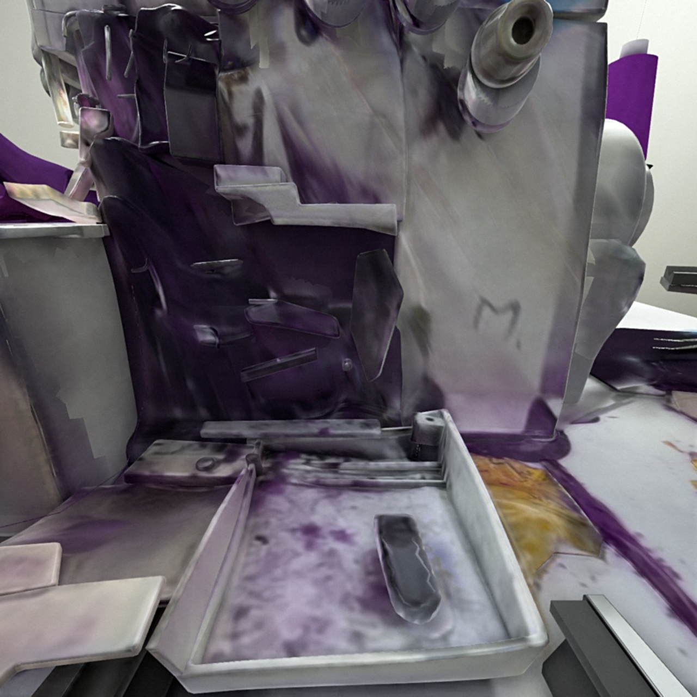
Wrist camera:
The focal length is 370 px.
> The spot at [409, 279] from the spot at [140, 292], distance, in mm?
112
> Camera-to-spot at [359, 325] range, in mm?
154
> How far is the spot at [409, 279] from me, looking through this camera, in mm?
158
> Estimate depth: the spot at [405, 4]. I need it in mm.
125
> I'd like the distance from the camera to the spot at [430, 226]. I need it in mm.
152
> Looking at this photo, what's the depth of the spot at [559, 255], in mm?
157
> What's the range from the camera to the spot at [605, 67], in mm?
140
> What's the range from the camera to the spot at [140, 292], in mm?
150
